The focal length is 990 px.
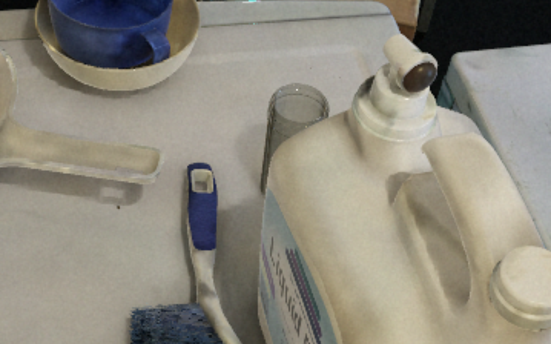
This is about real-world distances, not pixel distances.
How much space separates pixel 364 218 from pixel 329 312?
6.0 cm

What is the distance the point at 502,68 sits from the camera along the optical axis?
3.552 ft

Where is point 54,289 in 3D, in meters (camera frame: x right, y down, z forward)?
(-0.166, 0.088, 0.753)

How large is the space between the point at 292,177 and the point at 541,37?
2.142m

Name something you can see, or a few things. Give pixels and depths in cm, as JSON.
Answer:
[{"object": "large white detergent jug", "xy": [399, 183], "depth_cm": 59.3}, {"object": "blue hand brush", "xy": [197, 335], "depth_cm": 69.6}]

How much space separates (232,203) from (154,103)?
0.131 metres

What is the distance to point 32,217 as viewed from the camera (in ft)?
2.612

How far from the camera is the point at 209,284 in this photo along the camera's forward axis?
73.6cm

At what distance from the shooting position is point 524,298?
459 millimetres

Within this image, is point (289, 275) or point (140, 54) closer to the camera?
point (289, 275)

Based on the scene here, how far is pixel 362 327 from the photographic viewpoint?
1.792ft

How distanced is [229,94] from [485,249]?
458 mm

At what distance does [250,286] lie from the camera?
0.769m

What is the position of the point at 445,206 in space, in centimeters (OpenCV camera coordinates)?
(9.7, 2.0, 56.0)

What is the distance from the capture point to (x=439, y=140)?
1.735ft

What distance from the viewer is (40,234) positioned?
0.786 metres

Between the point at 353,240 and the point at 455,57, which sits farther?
the point at 455,57

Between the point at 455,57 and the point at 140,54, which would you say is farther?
the point at 455,57
